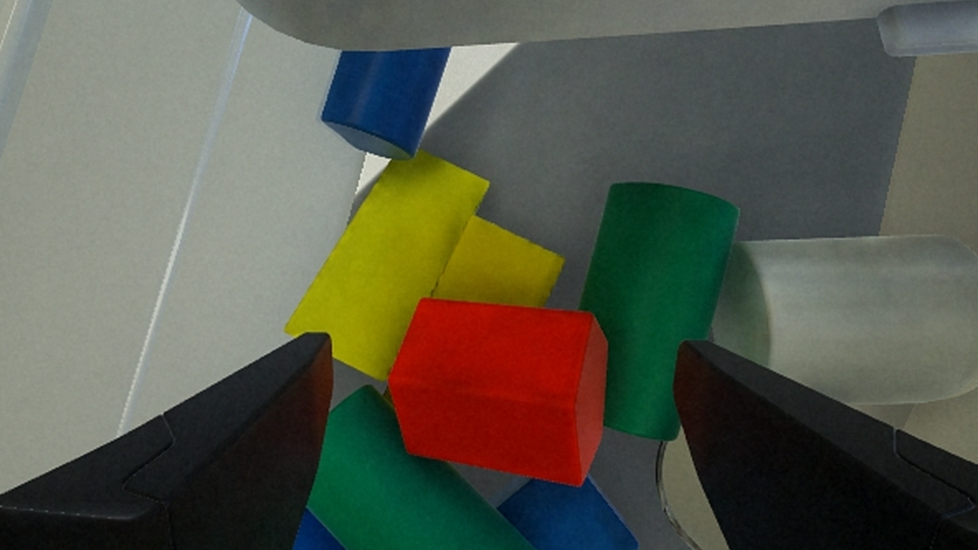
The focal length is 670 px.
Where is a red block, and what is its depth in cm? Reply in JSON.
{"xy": [506, 395], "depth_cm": 13.2}
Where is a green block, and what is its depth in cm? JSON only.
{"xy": [415, 507], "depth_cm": 14.8}
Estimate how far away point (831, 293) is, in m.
0.147
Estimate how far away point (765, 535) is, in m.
0.081
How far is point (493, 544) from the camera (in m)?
0.149
